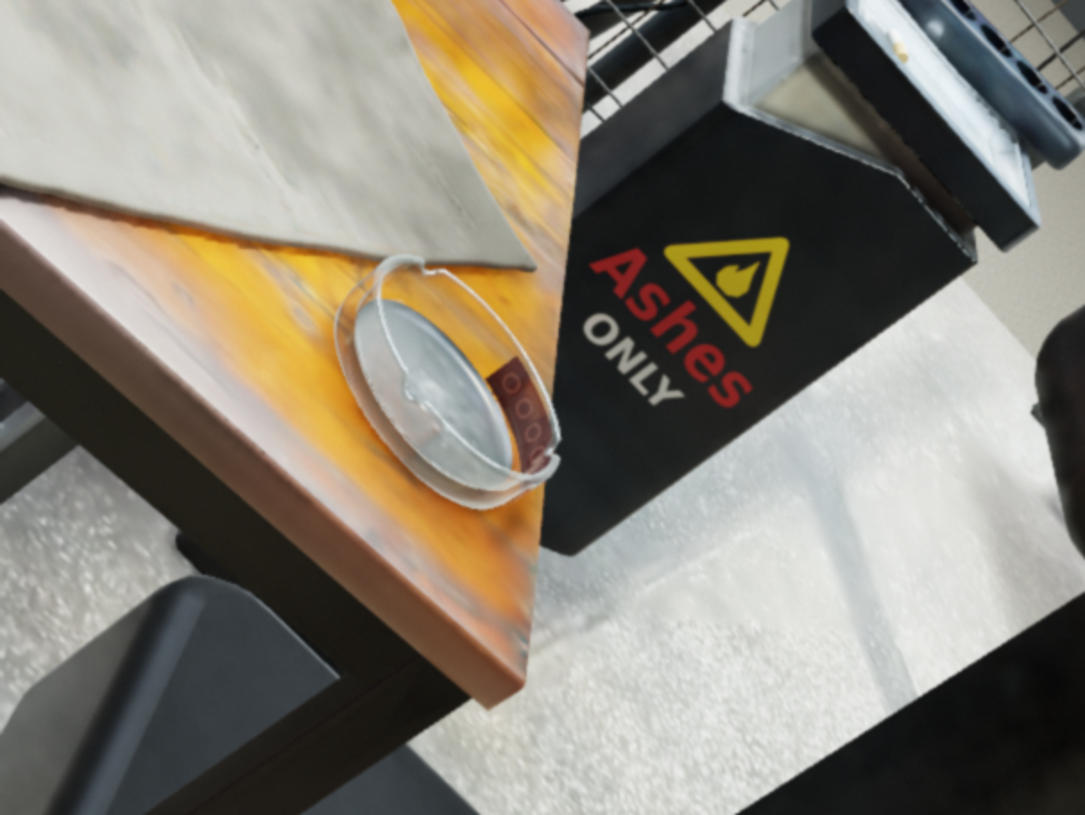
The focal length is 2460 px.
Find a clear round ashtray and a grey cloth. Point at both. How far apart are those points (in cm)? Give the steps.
Clear round ashtray: at (418, 402), depth ≈ 93.9 cm
Grey cloth: at (196, 56), depth ≈ 101.0 cm
Difference in the image plane ≈ 17.2 cm
Depth difference = 101.0 - 93.9 = 7.1 cm
Distance = sqrt(difference in the image plane^2 + depth difference^2) = sqrt(17.2^2 + 7.1^2) = 18.6 cm
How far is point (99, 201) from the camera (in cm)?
87.7
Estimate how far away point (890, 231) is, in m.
1.956
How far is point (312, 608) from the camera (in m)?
0.926
